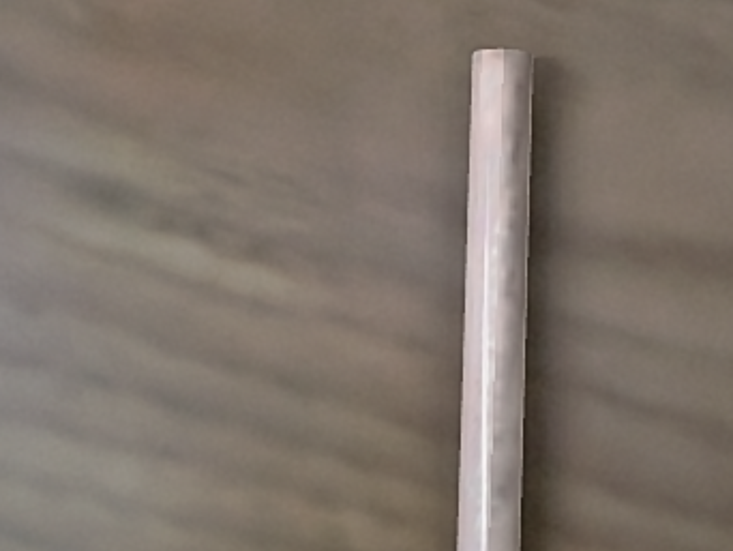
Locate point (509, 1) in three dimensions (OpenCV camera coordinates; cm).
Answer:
(1.5, -2.9, 16.0)

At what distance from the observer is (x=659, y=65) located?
159 millimetres

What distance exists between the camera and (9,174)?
163 mm

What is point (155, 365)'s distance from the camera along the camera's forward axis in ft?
0.531

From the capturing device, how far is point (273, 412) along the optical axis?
16.1 cm

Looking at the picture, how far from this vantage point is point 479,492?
15.1 cm

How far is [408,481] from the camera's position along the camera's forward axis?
0.524ft

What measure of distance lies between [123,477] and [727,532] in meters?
0.063

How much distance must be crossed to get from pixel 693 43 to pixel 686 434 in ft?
0.135

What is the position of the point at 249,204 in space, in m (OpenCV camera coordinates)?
(-0.012, -0.008, 0.162)

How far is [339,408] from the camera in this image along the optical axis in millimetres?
160

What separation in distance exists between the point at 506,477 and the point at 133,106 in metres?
0.055

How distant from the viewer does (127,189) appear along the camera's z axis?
0.533 feet

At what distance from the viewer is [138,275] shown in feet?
0.532

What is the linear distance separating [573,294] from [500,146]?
0.061 feet

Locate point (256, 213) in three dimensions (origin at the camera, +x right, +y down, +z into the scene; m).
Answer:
(-0.012, -0.007, 0.161)
